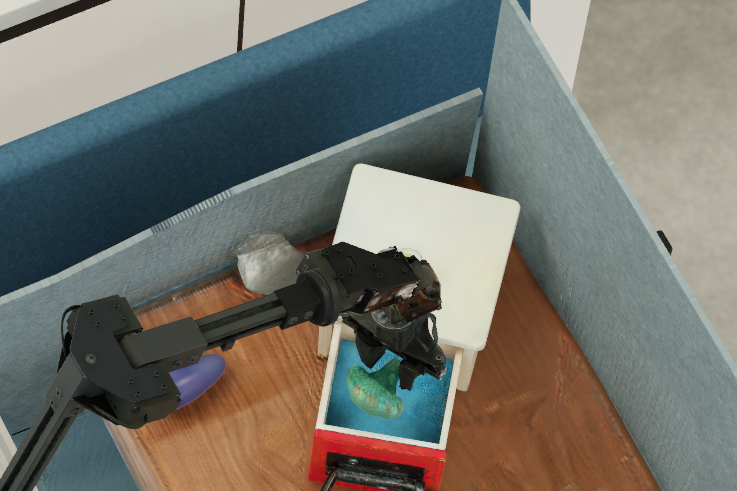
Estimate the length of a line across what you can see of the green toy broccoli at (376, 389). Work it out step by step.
Actual size ~ 4.0 cm
Edges: (349, 391), (395, 388)
Size in the image = sqrt((395 - 349)**2 + (391 - 388)**2) = 46 px
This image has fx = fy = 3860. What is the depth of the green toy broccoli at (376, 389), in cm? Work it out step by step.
Depth = focal length * actual size / size in the image = 3860 * 4.0 / 46 = 335.7 cm
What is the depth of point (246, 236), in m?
3.419
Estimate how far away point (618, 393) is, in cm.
336.5
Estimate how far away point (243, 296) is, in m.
3.423
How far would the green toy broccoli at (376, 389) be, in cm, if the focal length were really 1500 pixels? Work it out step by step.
Depth = focal length * actual size / size in the image = 1500 * 4.0 / 46 = 130.4 cm
